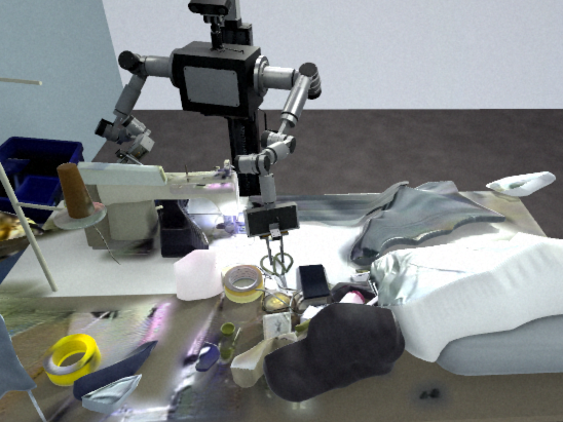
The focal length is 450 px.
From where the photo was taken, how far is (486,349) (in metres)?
0.986

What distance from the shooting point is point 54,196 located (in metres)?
1.783

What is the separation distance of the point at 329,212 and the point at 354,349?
0.724 metres

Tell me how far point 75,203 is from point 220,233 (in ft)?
1.803

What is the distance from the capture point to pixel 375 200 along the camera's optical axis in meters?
1.667

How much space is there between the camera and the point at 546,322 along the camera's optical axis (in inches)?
40.11

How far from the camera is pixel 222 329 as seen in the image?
1217mm

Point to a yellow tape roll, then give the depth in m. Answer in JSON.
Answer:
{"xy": [90, 347], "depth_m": 1.148}

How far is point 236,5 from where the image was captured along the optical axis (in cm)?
184.2

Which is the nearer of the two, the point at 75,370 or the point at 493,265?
the point at 493,265

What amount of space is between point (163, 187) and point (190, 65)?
57.8cm

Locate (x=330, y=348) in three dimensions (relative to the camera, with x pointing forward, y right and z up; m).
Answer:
(0.968, 0.106, -0.297)

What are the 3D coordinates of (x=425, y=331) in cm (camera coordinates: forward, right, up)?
(99.0, 32.4, -27.0)

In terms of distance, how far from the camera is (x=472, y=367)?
0.999 meters

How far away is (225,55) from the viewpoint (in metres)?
1.736

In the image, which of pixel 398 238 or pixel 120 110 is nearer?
pixel 398 238

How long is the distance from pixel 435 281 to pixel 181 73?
1.283 meters

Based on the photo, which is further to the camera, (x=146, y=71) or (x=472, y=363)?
(x=146, y=71)
